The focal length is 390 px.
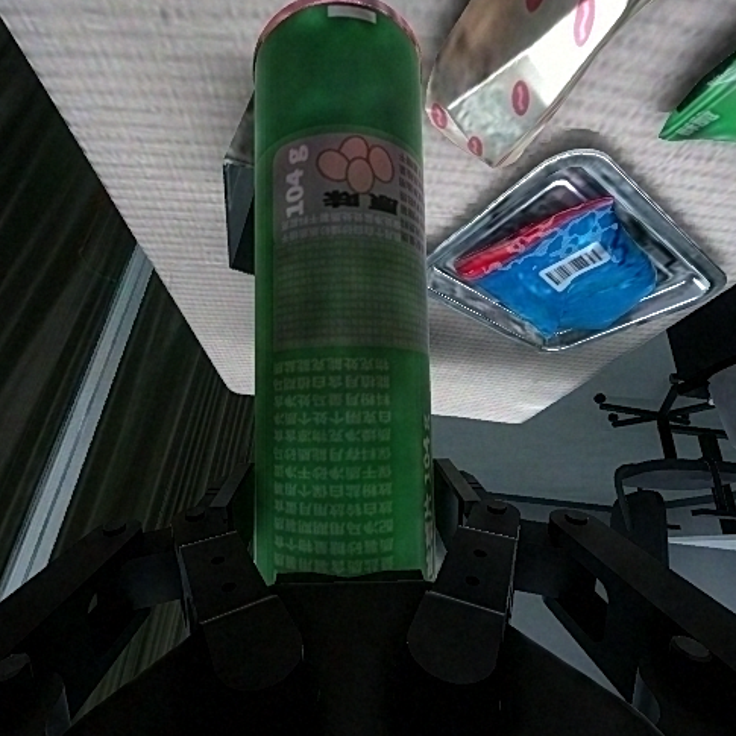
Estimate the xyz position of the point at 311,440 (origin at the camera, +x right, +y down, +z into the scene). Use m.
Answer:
(-0.017, 0.021, 0.111)

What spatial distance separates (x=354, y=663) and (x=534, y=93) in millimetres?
280

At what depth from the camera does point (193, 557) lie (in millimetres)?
74

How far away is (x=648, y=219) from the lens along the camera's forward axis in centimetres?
32.8

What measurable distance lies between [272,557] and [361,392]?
5.7 centimetres

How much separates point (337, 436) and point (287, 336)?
0.034 meters

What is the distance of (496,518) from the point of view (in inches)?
3.99

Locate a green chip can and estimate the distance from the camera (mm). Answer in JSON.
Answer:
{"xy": [317, 301], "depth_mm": 116}

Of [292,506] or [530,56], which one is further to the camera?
[530,56]

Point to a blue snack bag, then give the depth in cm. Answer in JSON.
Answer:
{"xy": [601, 273], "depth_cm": 36.8}

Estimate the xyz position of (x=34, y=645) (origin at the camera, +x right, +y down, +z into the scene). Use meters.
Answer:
(-0.058, 0.048, 0.060)

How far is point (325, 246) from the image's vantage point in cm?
11.8

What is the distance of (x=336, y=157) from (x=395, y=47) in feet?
0.151

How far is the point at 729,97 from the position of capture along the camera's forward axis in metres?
0.239

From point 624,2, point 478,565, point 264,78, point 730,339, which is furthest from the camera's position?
point 730,339

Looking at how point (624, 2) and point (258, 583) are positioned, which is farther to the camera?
point (624, 2)

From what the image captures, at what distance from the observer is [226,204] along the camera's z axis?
0.830 feet

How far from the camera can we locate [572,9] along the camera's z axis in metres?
0.203

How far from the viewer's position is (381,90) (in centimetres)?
12.9
